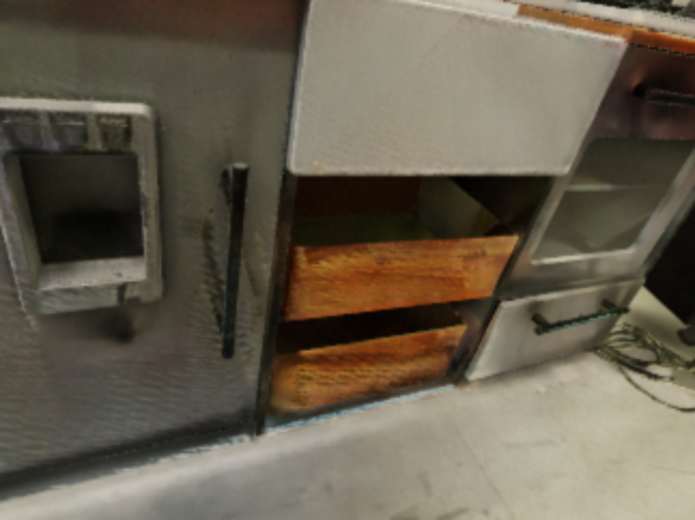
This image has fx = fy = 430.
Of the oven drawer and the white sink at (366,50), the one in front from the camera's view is the white sink.
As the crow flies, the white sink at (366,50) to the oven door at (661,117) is 0.455 m.
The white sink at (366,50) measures 0.151 m across.
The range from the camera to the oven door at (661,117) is 0.565 m.
